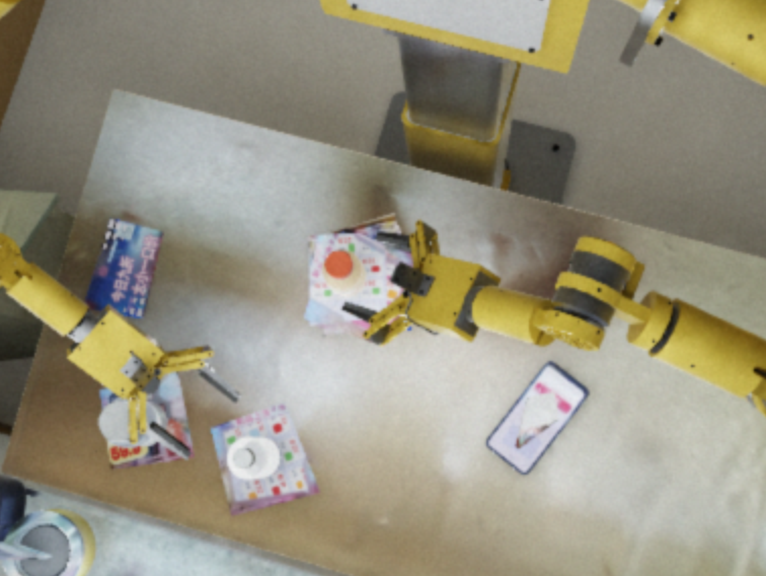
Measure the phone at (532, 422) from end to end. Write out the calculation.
Actual span ≈ 16.0 cm
Edge pixels: (504, 460), (570, 375)
Span in pixels = sqrt((570 - 504)^2 + (460 - 375)^2) = 108 px
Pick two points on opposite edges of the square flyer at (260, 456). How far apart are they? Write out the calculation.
Actual span ≈ 14.1 cm
Edge pixels: (246, 415), (276, 504)
Span in pixels = sqrt((276 - 246)^2 + (504 - 415)^2) = 94 px
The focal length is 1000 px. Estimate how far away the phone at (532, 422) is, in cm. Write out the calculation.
Depth = focal length * actual span / span in pixels = 1000 * 16.0 / 108 = 148.1 cm
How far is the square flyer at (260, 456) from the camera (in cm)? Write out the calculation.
Depth = focal length * actual span / span in pixels = 1000 * 14.1 / 94 = 150.0 cm
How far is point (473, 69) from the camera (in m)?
1.297
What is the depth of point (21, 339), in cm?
204.5
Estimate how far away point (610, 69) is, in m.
2.347
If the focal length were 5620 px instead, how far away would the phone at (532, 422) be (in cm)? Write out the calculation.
Depth = focal length * actual span / span in pixels = 5620 * 16.0 / 108 = 832.6 cm
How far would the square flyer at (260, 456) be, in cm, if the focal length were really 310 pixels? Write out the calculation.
Depth = focal length * actual span / span in pixels = 310 * 14.1 / 94 = 46.5 cm
